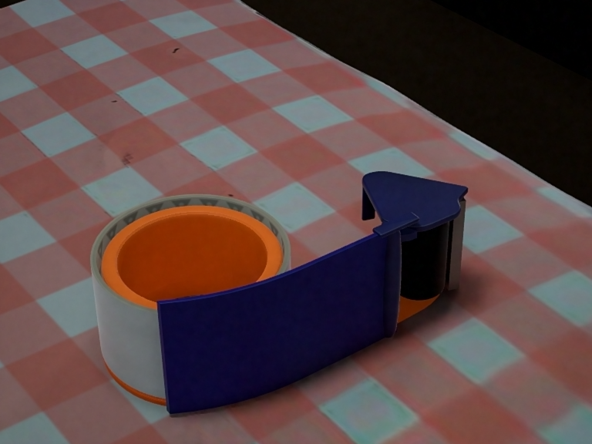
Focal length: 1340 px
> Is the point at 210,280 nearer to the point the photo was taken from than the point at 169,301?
No.
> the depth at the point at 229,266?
576 mm.
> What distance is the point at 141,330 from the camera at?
515 mm.
